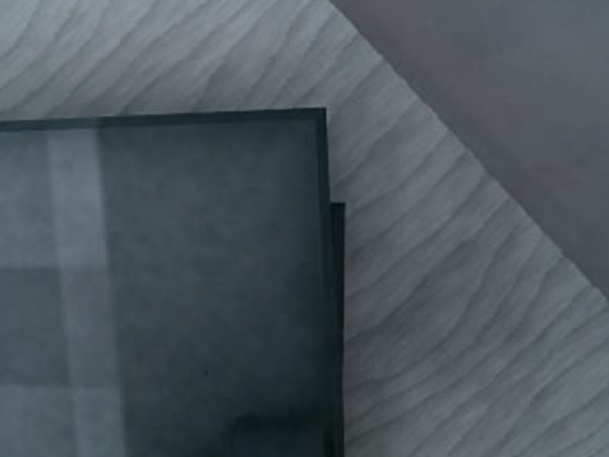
* **the spot at (x=604, y=59) range from camera:** 223 millimetres
* **the spot at (x=103, y=392) → the spot at (x=230, y=412) length:** 15 millimetres
* **the spot at (x=541, y=59) observed depth:** 220 millimetres
* **depth of the spot at (x=230, y=412):** 81 millimetres
* **less depth (the spot at (x=182, y=134) vs the spot at (x=406, y=403)):** The spot at (x=182, y=134)
